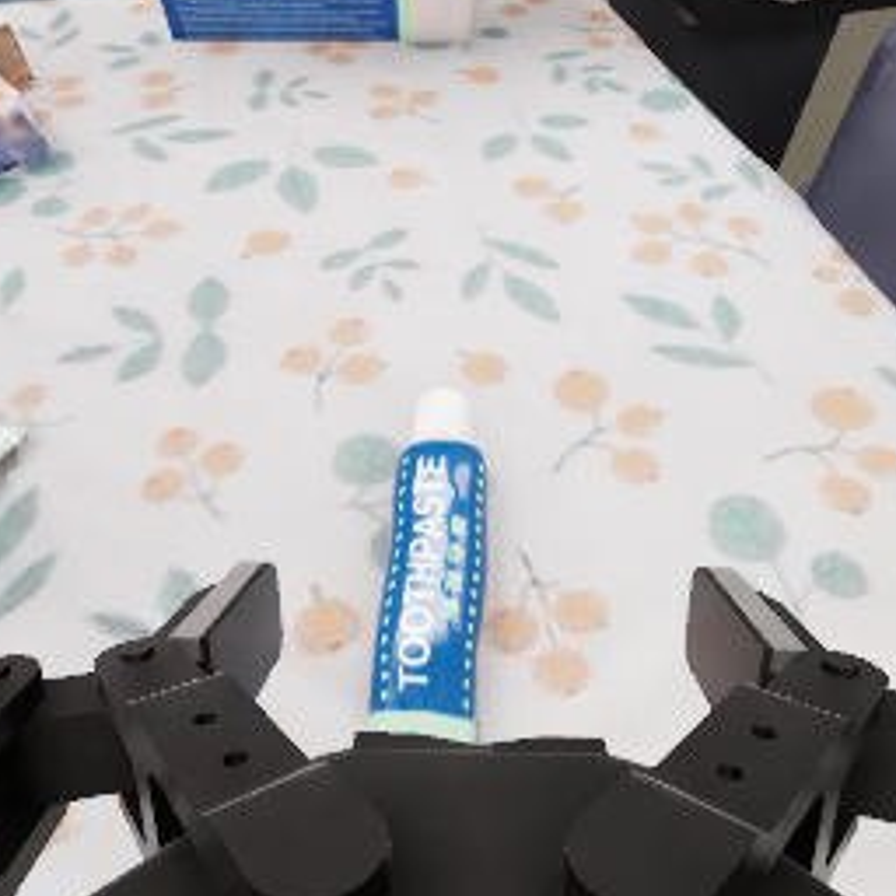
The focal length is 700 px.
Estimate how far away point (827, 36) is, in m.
0.578
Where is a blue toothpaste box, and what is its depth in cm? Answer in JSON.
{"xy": [376, 5], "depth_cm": 49.8}
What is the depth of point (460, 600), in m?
0.246
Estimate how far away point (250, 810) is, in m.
0.061
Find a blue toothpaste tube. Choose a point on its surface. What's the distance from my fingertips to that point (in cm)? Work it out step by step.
Where the fingertips would meet: pixel (481, 596), depth ≈ 15.2 cm
Blue toothpaste tube: pixel (421, 656), depth ≈ 23.5 cm
Forward = object depth - fingertip depth = 23.5 - 15.2 = 8.3 cm
Right of the fingertips ≈ -1.6 cm
Down from the fingertips ≈ 2.9 cm
Straight-line distance = sqrt(forward^2 + right^2 + down^2) = sqrt(8.3^2 + (-1.6)^2 + 2.9^2) = 8.9 cm
